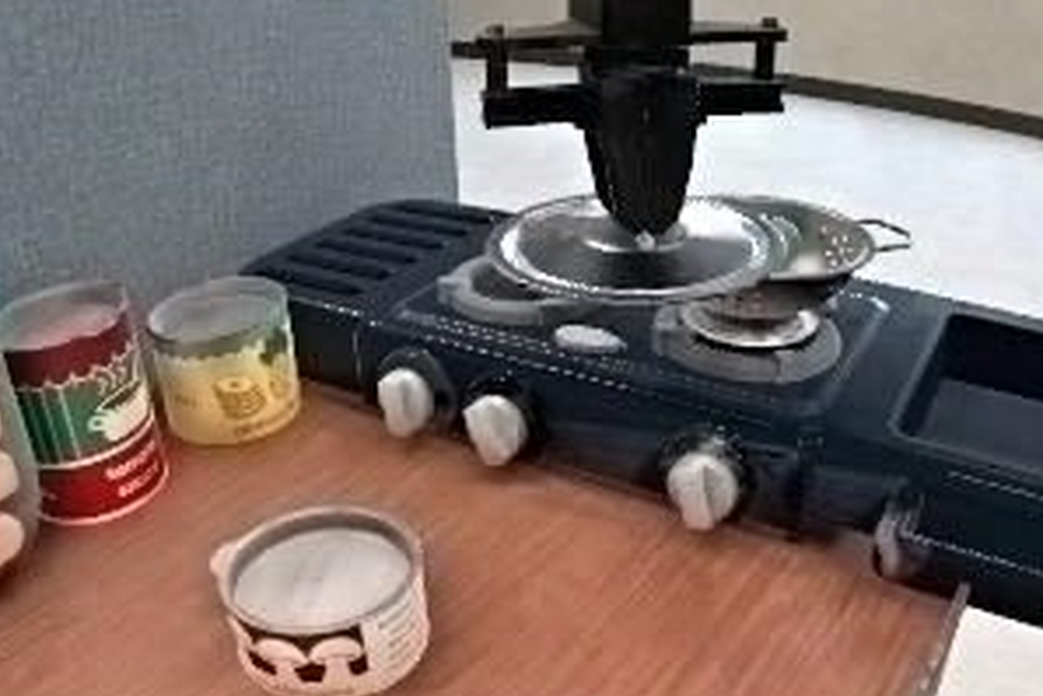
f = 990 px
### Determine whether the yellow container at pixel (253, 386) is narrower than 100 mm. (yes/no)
Yes

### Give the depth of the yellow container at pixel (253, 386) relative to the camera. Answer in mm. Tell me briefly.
Estimated at 426 mm.

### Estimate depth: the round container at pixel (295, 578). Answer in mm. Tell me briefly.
About 316 mm.

